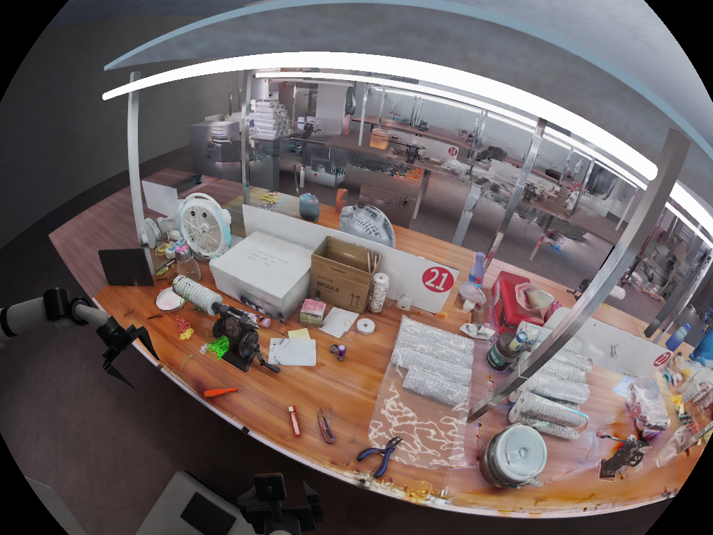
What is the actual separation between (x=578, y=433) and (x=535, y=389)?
243 mm

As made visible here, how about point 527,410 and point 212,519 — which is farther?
point 212,519

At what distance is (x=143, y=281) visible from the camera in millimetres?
799

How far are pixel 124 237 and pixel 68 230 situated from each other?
24.58 inches

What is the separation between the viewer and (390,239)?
0.91m

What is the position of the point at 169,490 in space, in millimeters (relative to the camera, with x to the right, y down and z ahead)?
(-771, 918, 651)

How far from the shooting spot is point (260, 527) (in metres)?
0.27

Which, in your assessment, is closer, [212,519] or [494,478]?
[494,478]

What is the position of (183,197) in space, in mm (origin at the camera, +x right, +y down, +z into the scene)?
(-1062, -430, 1390)

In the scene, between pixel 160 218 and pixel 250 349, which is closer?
pixel 250 349

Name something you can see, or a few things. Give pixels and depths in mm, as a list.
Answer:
- black tablet [131, 274]: 776 mm
- white box [264, 305]: 790 mm
- white desk fan [203, 237]: 906 mm
- brown cardboard box [340, 276]: 813 mm
- round lidded container [490, 464]: 460 mm

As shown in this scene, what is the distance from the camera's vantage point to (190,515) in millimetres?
592

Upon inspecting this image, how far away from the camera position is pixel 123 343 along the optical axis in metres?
0.35

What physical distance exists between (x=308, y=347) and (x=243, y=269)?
0.32m

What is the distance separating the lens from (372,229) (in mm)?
907

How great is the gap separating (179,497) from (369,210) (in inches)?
54.59

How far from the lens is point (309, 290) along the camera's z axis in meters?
0.92

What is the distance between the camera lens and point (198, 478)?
31.31 inches
